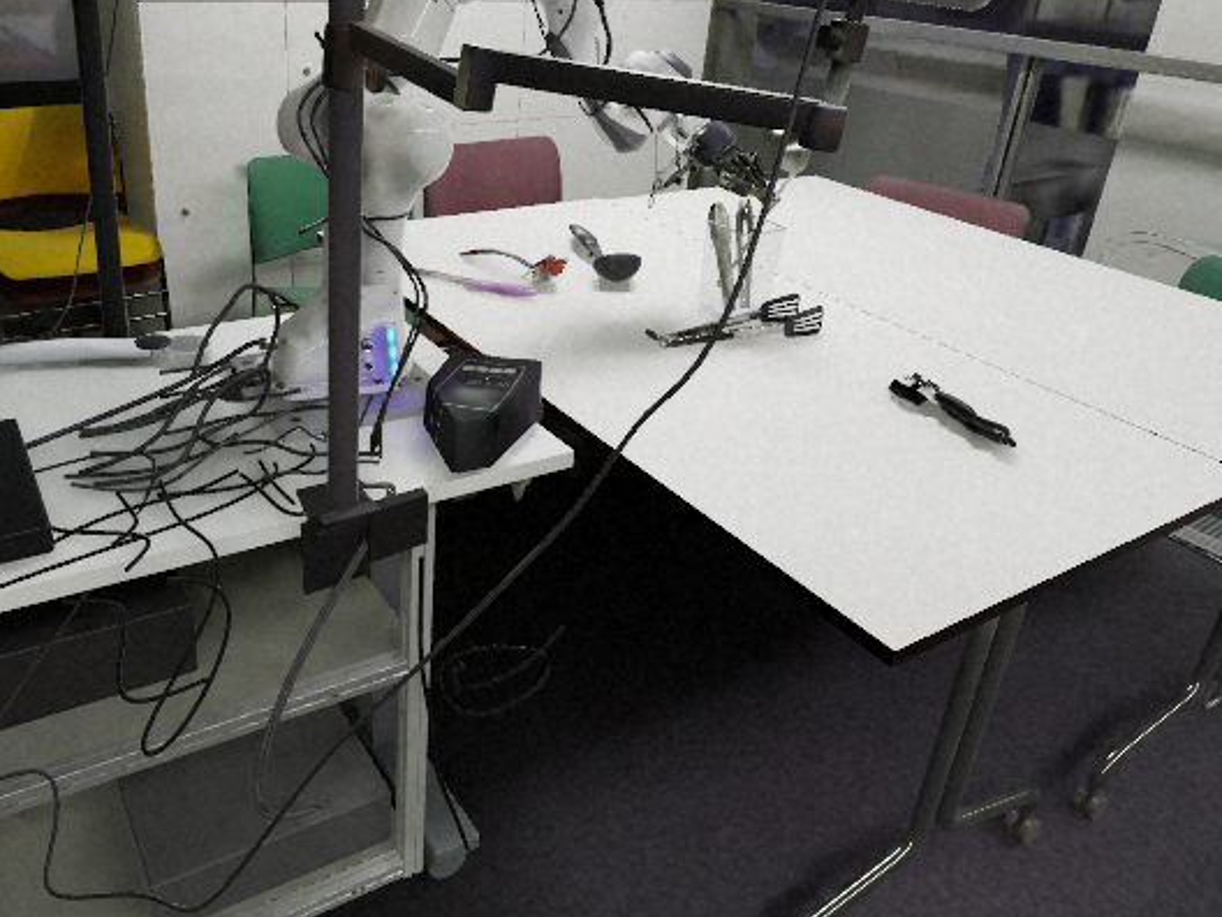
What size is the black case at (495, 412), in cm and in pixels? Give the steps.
Actual size ≈ 15.8 cm
Endpoints: (424, 412), (540, 412)
Apparent size = 540 - 424 = 116 px
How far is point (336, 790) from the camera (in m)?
1.508
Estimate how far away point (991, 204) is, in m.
2.602
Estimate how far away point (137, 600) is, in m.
1.286
